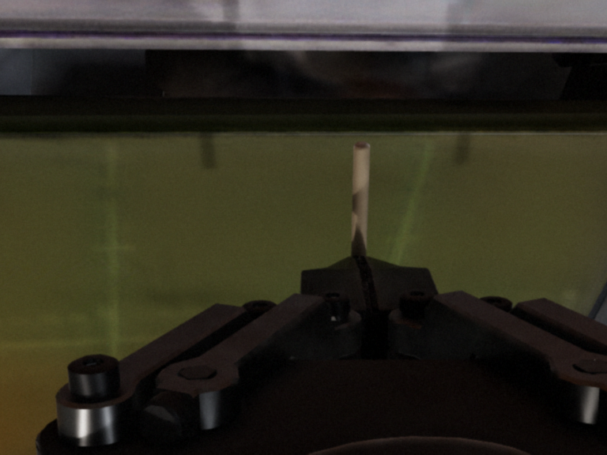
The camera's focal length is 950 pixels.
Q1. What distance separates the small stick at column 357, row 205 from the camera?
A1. 21.3 centimeters

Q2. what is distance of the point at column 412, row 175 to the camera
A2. 31.6 centimeters

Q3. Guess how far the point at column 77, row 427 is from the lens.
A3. 11.7 centimeters

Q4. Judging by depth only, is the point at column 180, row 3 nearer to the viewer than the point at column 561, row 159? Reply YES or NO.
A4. YES

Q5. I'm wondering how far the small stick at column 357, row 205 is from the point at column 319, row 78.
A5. 72.2 centimeters

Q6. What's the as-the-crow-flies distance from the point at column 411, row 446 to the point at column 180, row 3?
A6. 16.0 centimeters

